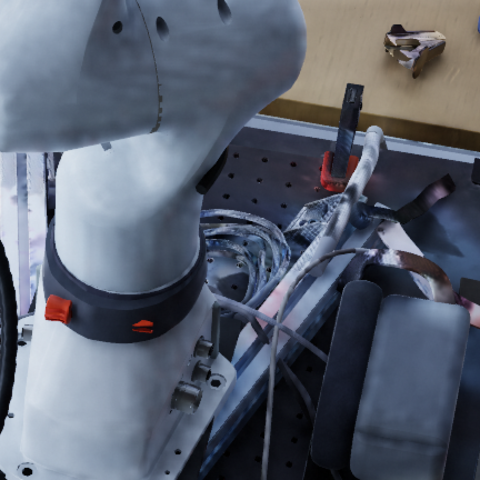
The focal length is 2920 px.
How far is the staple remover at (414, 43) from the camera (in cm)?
263.4
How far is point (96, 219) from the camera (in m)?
2.155
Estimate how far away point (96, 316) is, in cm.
219.8
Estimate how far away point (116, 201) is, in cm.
214.6
